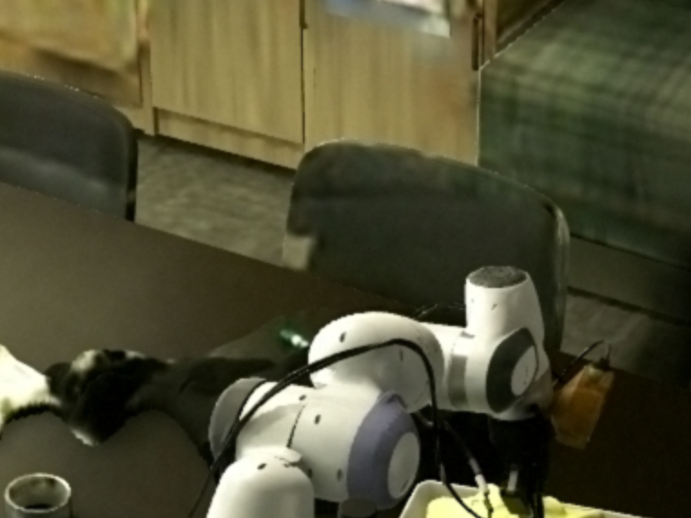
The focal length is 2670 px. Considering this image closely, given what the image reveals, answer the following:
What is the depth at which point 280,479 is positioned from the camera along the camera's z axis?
2.600m

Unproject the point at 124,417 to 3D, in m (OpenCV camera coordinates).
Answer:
(-0.326, 0.234, 3.932)

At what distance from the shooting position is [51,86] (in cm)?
470.5

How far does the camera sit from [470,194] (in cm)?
441.8

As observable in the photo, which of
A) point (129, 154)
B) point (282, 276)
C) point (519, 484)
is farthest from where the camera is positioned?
point (129, 154)

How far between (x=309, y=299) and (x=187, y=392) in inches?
14.24

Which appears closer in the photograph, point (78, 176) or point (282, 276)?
point (282, 276)

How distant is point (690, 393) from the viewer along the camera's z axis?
400.3cm

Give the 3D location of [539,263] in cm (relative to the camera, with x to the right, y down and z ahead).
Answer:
(31.5, 0.7, 435.1)

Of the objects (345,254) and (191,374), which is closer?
(191,374)

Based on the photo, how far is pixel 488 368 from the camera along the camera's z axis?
299.5cm

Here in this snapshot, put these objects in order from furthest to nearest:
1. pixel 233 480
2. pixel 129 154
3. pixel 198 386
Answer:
1. pixel 129 154
2. pixel 198 386
3. pixel 233 480

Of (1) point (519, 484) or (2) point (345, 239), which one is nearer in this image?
(1) point (519, 484)

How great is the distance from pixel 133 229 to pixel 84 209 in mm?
109

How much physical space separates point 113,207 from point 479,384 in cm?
174.1

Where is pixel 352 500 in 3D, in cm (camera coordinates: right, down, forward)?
(0.6, 19.3, 213.0)

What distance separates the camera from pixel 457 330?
9.986ft

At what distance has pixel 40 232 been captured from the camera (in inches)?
173.40

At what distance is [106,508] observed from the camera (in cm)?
375.2

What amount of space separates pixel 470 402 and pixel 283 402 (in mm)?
395

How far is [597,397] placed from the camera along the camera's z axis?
10.335 feet

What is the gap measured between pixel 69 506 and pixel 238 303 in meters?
0.625

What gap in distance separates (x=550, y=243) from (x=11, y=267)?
2.858 feet
